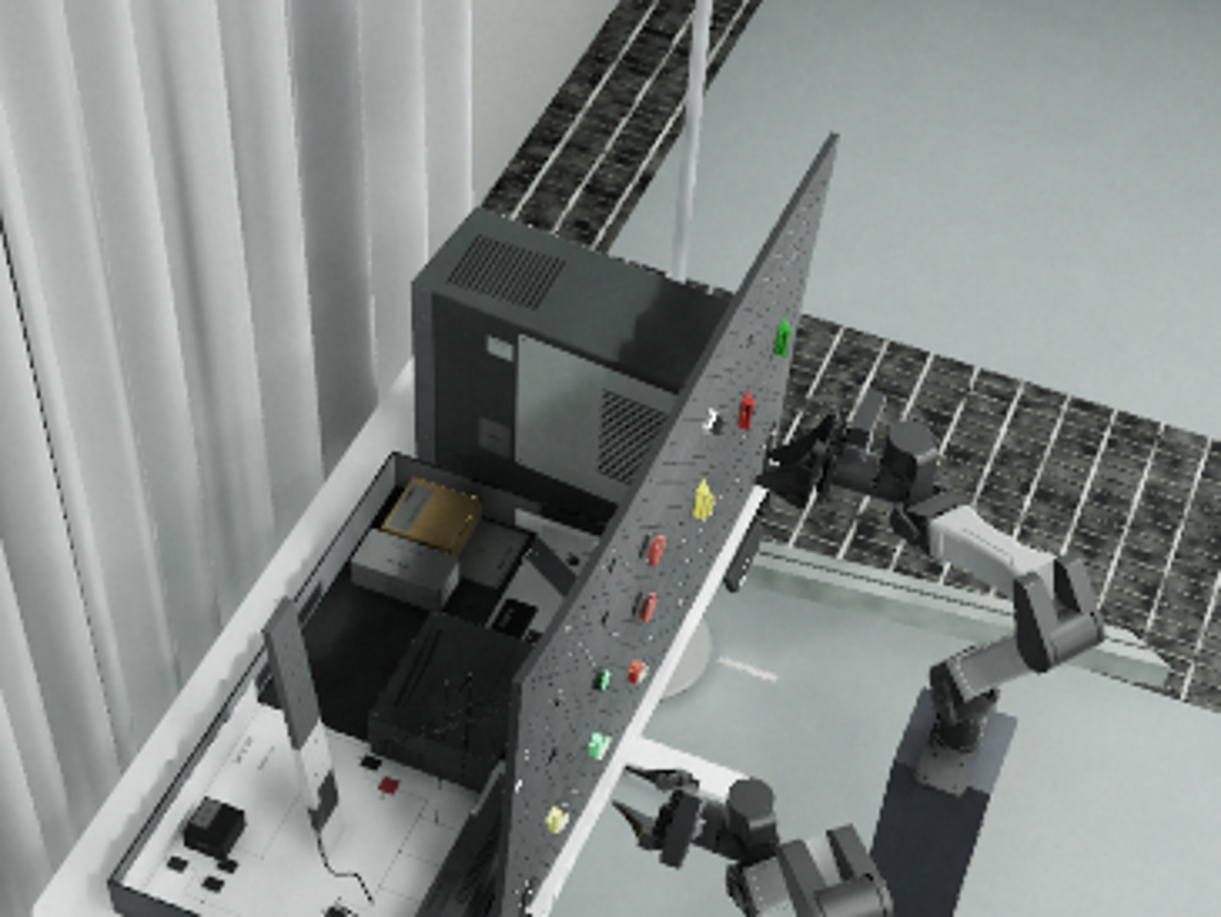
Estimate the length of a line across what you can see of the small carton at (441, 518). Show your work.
Actual span ≈ 12.3 cm
Endpoints: (395, 502), (474, 530)
Apparent span = √((474 − 395)² + (530 − 502)²) = 84 px
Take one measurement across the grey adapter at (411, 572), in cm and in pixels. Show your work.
Actual span ≈ 15.0 cm
Endpoints: (354, 553), (454, 587)
Apparent span = √((454 − 354)² + (587 − 553)²) = 106 px
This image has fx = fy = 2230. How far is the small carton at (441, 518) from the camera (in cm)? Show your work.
Depth = focal length × actual span ÷ apparent span = 2230 × 12.3 ÷ 84 = 326.5 cm
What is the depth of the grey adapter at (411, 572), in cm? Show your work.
Depth = focal length × actual span ÷ apparent span = 2230 × 15.0 ÷ 106 = 315.6 cm
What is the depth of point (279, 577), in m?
3.219
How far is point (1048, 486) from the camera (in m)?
4.529
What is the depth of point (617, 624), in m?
2.697
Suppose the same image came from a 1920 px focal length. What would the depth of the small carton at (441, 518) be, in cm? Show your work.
Depth = focal length × actual span ÷ apparent span = 1920 × 12.3 ÷ 84 = 281.1 cm
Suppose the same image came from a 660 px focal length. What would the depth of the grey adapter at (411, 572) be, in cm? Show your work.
Depth = focal length × actual span ÷ apparent span = 660 × 15.0 ÷ 106 = 93.4 cm
